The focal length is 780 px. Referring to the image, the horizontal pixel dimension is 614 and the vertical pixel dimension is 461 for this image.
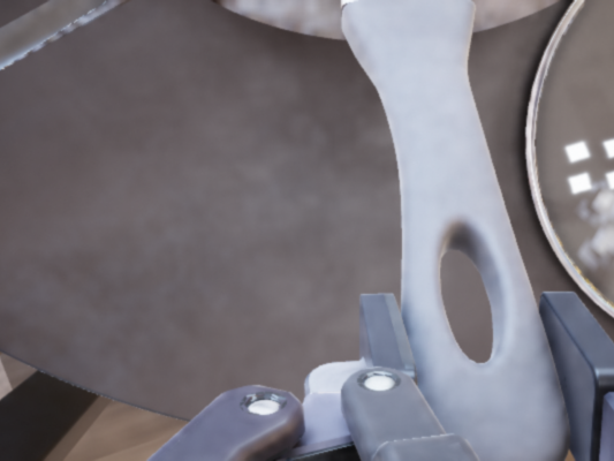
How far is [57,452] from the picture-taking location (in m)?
0.791

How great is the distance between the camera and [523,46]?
471 millimetres

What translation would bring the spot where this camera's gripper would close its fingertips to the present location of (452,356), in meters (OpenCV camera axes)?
(-0.006, 0.002, -0.018)

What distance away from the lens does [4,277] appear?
487mm

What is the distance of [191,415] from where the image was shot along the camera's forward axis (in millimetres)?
495

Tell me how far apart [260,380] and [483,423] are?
1.188 ft

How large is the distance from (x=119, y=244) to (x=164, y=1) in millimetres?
152

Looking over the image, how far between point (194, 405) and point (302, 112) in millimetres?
197

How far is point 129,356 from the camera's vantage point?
49.1cm

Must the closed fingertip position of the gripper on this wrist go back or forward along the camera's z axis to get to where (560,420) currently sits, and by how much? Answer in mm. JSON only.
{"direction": "back", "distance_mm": 24}

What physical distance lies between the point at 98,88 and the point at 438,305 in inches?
14.57

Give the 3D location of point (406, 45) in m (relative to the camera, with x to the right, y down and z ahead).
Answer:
(0.030, -0.055, 0.232)

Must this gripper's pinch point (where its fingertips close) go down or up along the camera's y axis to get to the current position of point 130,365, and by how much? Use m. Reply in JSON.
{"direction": "down", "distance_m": 0.064}

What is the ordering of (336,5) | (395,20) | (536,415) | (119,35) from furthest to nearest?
(119,35)
(336,5)
(395,20)
(536,415)

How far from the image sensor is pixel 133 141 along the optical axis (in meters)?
0.478

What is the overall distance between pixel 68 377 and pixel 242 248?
139 mm

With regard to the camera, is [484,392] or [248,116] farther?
[248,116]

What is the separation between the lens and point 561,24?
1.497 ft

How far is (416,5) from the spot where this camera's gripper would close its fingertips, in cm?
13.0

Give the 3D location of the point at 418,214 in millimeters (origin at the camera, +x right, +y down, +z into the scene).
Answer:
(25, -3, 171)

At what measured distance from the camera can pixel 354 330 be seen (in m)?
0.489

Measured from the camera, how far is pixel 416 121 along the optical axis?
0.193 metres

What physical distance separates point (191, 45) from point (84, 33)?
0.066 metres

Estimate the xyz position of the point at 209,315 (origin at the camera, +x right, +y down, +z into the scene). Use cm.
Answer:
(-6.2, 5.3, 48.8)

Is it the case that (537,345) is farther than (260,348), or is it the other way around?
(260,348)

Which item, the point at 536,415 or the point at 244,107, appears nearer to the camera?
the point at 536,415

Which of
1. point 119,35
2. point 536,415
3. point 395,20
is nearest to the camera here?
point 536,415
